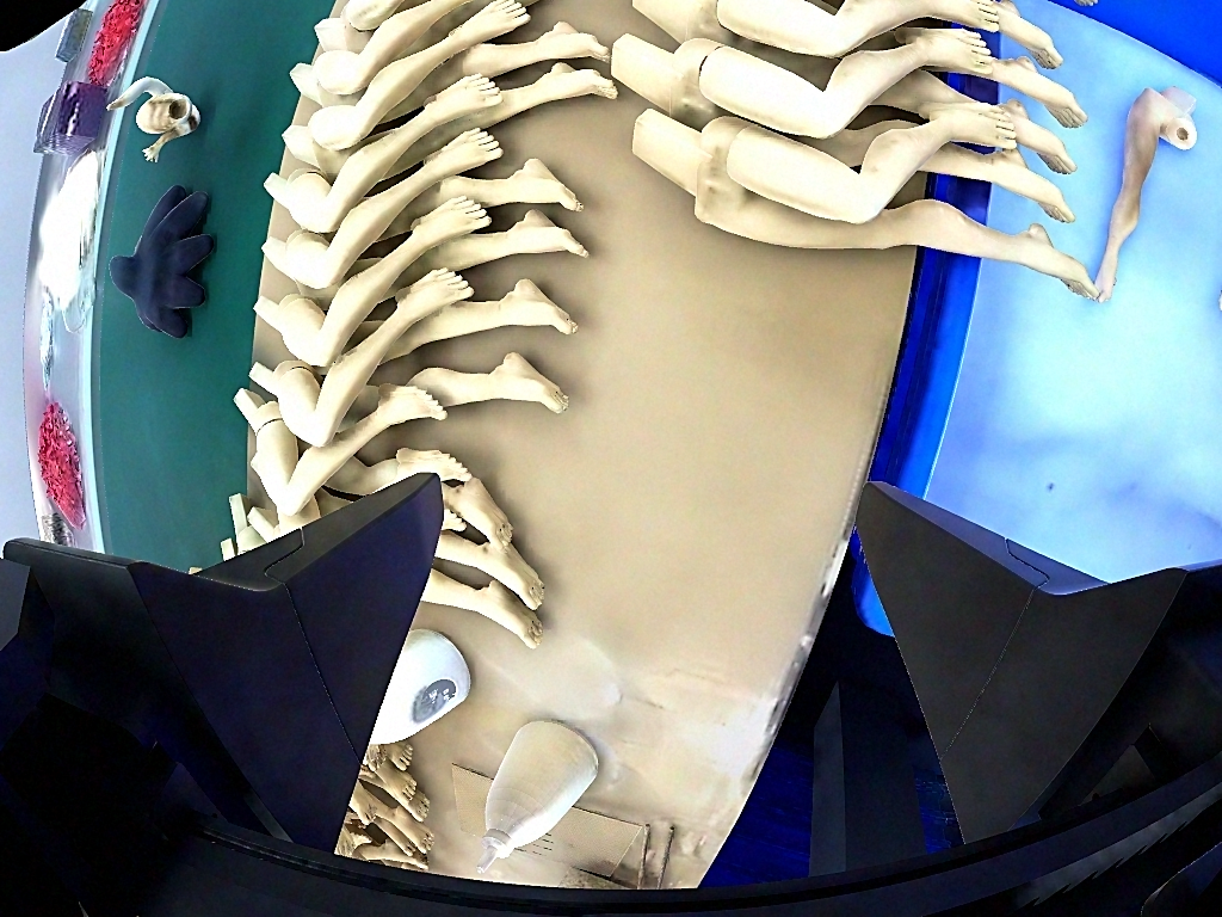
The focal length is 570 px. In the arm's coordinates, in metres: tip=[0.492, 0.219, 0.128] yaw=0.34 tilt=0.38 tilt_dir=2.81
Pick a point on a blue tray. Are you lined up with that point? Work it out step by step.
Blue tray: pixel (907, 459)
Going straight down, the gripper lands at: (731, 415)
Offset right in the picture ≈ 0.083 m
Offset up in the picture ≈ -0.014 m
Picture right, in the arm's axes = (cos(yaw), sin(yaw)) = (cos(0.34), sin(0.34)) = (0.943, 0.333)
Picture up, in the arm's axes = (-sin(yaw), cos(yaw)) = (-0.333, 0.943)
Move = offset right · picture right + offset up · picture up = 0.083 · (0.943, 0.333) + (-0.014) · (-0.333, 0.943) = (0.083, 0.014) m
Target = tip + move = (0.492, 0.219) + (0.083, 0.014) = (0.575, 0.233) m
Length of the move = √(0.083² + 0.014²) = 0.084 m
Lined up (within 0.02 m)? 0.084 ≥ 0.02, so no
